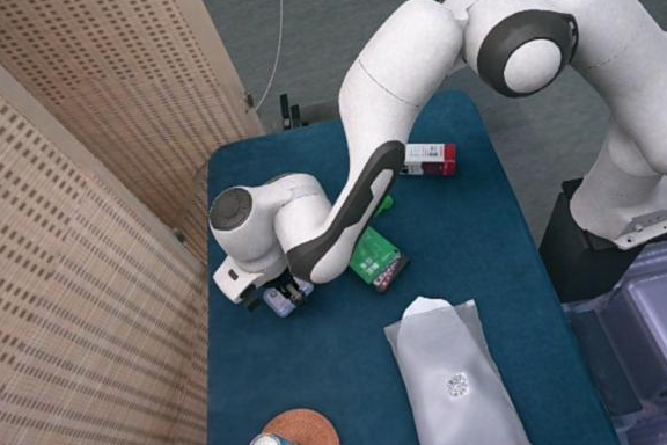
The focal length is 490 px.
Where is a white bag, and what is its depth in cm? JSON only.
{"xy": [449, 348], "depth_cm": 86.5}
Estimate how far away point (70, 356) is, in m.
0.805
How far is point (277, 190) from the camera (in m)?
0.727
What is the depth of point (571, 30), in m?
0.563
